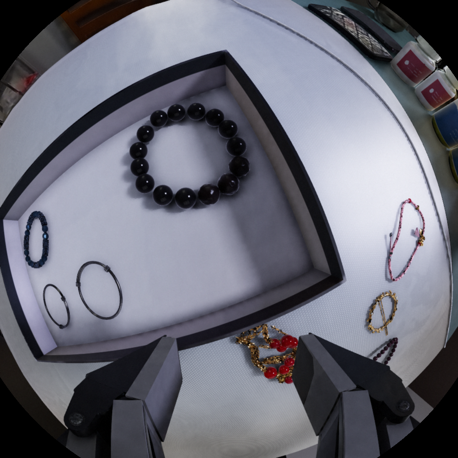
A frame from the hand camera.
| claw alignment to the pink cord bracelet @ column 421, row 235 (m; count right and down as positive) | (+0.206, -0.053) |
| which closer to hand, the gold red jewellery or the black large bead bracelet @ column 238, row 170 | gold red jewellery |
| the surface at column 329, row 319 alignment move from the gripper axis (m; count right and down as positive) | (+0.082, +0.017) |
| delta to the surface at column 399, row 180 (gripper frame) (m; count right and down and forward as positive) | (+0.172, -0.109, +0.061) |
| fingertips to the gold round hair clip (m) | 0.148 |
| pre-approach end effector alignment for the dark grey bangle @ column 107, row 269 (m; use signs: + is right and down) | (-0.102, -0.027) |
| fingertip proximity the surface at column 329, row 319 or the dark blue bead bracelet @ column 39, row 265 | surface at column 329, row 319 |
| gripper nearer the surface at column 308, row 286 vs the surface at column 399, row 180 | surface at column 308, row 286 |
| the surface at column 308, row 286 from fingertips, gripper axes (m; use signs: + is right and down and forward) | (+0.045, -0.024, +0.035) |
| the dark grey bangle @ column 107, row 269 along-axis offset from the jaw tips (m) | 0.057 |
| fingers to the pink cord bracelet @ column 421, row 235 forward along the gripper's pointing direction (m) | 0.056 |
